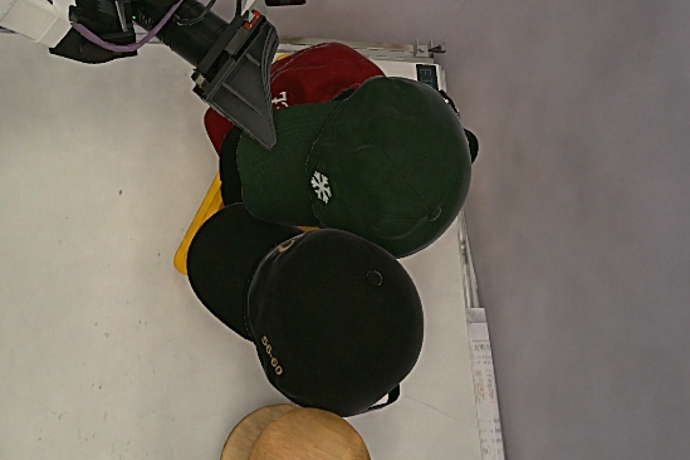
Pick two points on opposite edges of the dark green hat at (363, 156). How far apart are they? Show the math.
Physical size ≈ 20.1 cm
Edge pixels: (275, 132), (469, 187)
Apparent size = √((469 − 275)² + (187 − 132)²) = 202 px
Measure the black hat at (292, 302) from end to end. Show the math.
Physical size ≈ 27.2 cm
Edge pixels: (188, 250), (416, 364)
Apparent size = √((416 − 188)² + (364 − 250)²) = 255 px
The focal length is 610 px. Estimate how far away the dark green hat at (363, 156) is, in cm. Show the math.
Depth = focal length × physical size / apparent size = 610 × 20.1 / 202 = 60.7 cm
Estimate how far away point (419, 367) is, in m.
0.838
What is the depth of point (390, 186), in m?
0.561
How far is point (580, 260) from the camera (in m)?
0.651
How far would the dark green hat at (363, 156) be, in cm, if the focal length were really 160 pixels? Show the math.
Depth = focal length × physical size / apparent size = 160 × 20.1 / 202 = 15.9 cm
